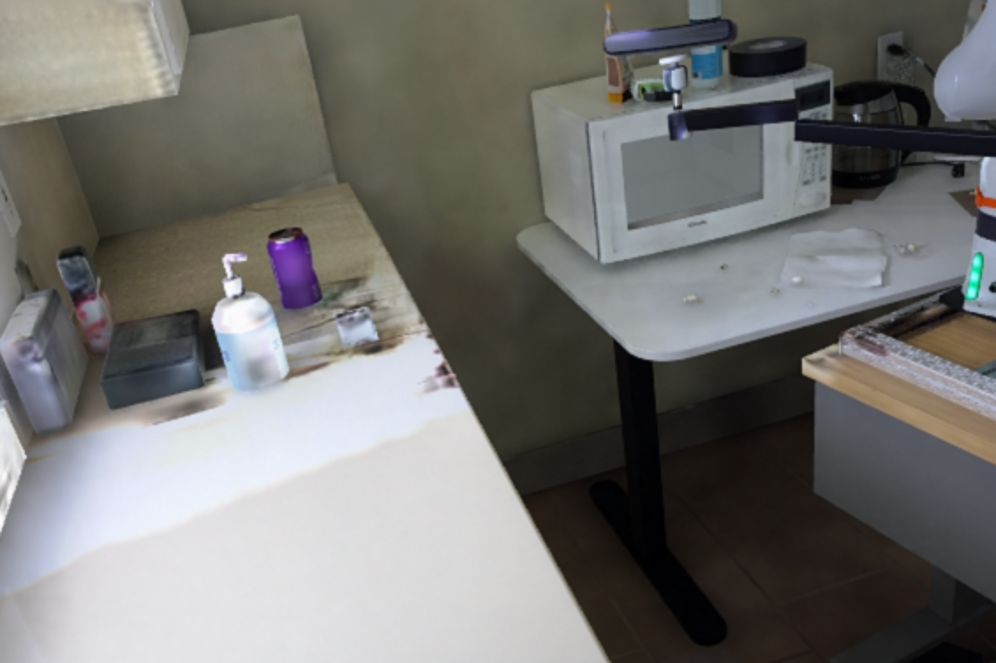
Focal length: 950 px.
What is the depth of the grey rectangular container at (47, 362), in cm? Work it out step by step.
Actual size: about 18.1 cm
Edges: (21, 301), (72, 418)
Size in the image = sqrt((72 - 21)^2 + (418 - 301)^2) = 128 px
Depth = focal length * actual size / size in the image = 950 * 18.1 / 128 = 134.3 cm
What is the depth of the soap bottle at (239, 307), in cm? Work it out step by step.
Actual size: about 17.9 cm
Edges: (225, 256), (263, 387)
Size in the image = sqrt((263 - 225)^2 + (387 - 256)^2) = 136 px
Depth = focal length * actual size / size in the image = 950 * 17.9 / 136 = 125.0 cm
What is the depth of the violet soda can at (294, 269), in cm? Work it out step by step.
Actual size: about 12.6 cm
Edges: (284, 229), (304, 308)
Size in the image = sqrt((304 - 284)^2 + (308 - 229)^2) = 81 px
Depth = focal length * actual size / size in the image = 950 * 12.6 / 81 = 147.8 cm
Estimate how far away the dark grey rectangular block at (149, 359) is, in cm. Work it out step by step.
Actual size: about 14.5 cm
Edges: (102, 369), (206, 348)
Size in the image = sqrt((206 - 102)^2 + (369 - 348)^2) = 106 px
Depth = focal length * actual size / size in the image = 950 * 14.5 / 106 = 130.0 cm
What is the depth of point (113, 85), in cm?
133.7
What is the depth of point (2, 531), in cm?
106.5
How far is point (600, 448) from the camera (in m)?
2.64
